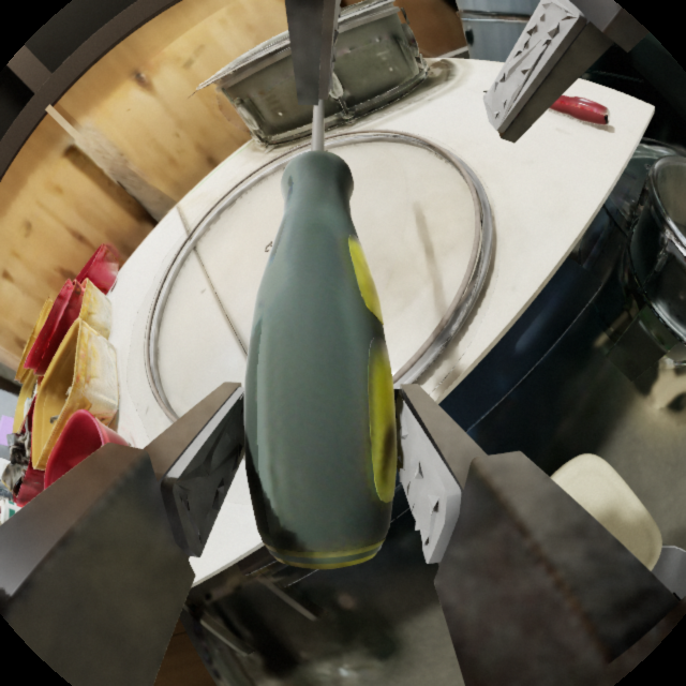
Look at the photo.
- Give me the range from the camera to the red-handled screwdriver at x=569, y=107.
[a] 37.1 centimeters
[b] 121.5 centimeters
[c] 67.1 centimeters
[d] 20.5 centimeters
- [d] 20.5 centimeters
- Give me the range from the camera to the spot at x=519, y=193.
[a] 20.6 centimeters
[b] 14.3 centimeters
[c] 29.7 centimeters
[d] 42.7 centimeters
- [a] 20.6 centimeters
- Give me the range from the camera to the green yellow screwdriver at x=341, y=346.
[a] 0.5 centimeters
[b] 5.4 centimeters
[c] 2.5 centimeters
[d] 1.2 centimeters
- [b] 5.4 centimeters
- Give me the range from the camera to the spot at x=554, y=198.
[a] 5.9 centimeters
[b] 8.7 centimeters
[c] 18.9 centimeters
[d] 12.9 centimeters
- [c] 18.9 centimeters
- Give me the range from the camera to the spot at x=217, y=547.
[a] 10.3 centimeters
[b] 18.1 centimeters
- [b] 18.1 centimeters
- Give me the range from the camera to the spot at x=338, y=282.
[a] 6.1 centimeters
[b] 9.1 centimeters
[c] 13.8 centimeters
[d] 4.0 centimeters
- [a] 6.1 centimeters
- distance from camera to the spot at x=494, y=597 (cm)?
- 1.9 centimeters
